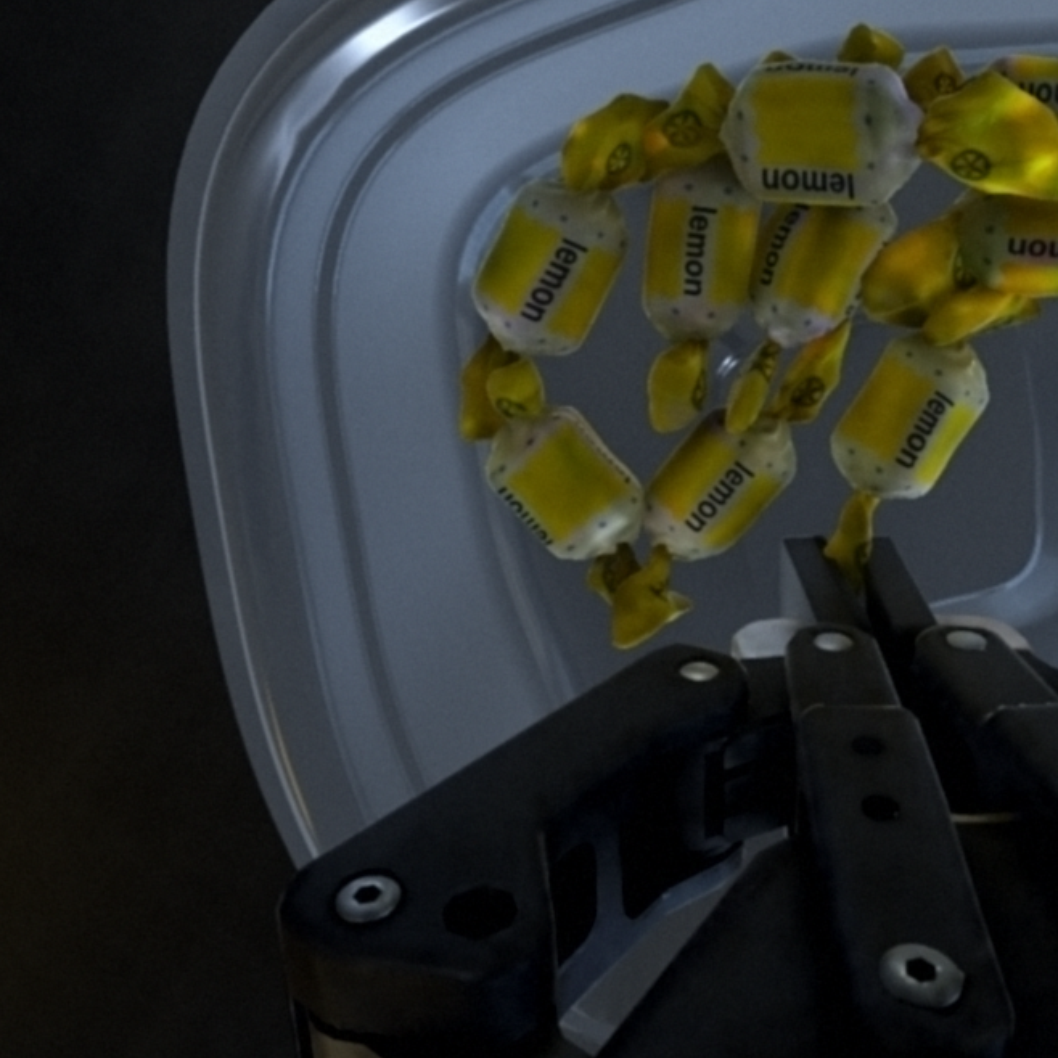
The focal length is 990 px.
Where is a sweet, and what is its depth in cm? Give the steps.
Position in the image: (938, 367)
Endpoints: (839, 521), (994, 289)
Size in the image = sqrt((994 - 839)**2 + (521 - 289)**2) = 279 px
Physical size ~ 4.2 cm
Depth = focal length * physical size / size in the image = 990 * 4.2 / 279 = 14.9 cm
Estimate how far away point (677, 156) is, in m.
0.14
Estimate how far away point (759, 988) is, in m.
0.07
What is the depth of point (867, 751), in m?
0.09
